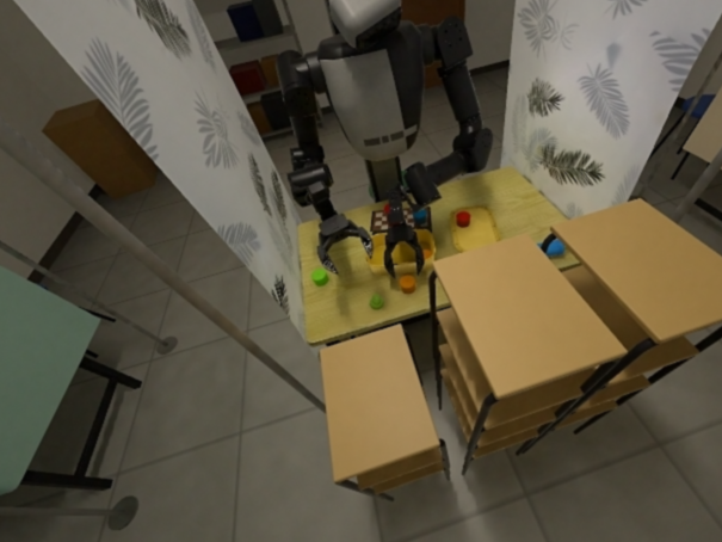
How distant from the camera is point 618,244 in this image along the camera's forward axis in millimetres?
528

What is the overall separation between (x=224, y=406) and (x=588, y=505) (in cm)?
172.9

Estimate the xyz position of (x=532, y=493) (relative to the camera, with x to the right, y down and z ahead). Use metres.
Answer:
(0.698, 0.893, 1.125)

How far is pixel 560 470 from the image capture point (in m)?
1.140

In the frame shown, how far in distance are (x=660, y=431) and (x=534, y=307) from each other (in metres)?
1.307

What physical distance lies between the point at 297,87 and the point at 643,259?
2.957 ft

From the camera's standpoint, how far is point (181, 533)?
1.398m

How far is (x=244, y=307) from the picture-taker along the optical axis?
2.135 meters

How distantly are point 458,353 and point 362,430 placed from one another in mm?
270

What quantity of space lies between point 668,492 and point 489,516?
2.262 feet

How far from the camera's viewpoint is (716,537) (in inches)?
35.58

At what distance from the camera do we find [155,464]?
1.615 m

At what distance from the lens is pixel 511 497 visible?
113.8 centimetres

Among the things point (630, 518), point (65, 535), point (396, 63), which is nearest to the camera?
point (396, 63)

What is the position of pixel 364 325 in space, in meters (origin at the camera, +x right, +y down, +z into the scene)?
(0.023, 0.171, 0.952)

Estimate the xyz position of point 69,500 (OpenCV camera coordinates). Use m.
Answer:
(-1.341, 1.079, 1.618)

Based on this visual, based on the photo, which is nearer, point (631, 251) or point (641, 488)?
point (631, 251)

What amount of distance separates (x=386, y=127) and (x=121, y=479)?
2.012 m

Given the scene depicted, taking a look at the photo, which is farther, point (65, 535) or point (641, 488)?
point (65, 535)

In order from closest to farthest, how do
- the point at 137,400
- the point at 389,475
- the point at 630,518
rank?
the point at 389,475 < the point at 630,518 < the point at 137,400

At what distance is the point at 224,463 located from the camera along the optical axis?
1.529 m

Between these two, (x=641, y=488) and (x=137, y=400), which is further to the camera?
(x=137, y=400)

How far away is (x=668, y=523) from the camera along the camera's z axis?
960 mm
